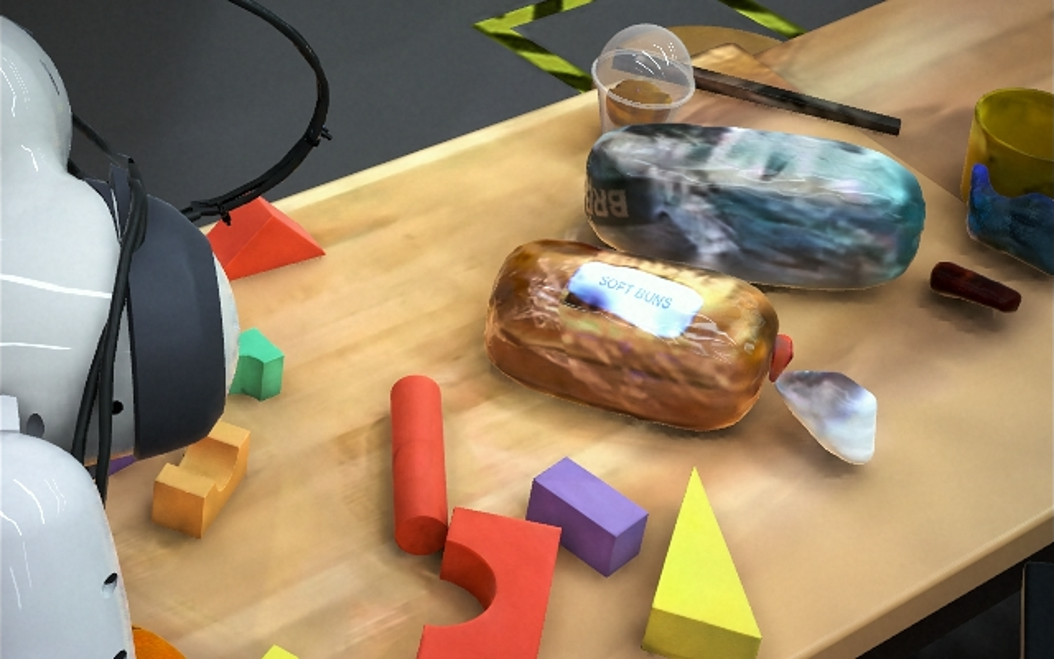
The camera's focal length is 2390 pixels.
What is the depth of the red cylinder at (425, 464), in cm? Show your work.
Real size ≈ 3.6 cm
Edges: (392, 466), (444, 464)
Apparent size = √((444 - 392)² + (466 - 464)²) = 52 px
Depth = focal length × real size / apparent size = 2390 × 3.6 / 52 = 165.5 cm
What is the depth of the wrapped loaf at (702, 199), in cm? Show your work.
Real size ≈ 26.9 cm
Edges: (584, 184), (923, 227)
Apparent size = √((923 - 584)² + (227 - 184)²) = 342 px
Depth = focal length × real size / apparent size = 2390 × 26.9 / 342 = 188.0 cm
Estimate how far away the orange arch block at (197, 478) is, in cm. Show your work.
Real size ≈ 8.6 cm
Edges: (165, 527), (234, 425)
Apparent size = √((234 - 165)² + (527 - 425)²) = 123 px
Depth = focal length × real size / apparent size = 2390 × 8.6 / 123 = 167.1 cm
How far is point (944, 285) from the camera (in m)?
1.918
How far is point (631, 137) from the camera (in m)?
1.894
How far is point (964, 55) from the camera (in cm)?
226.1
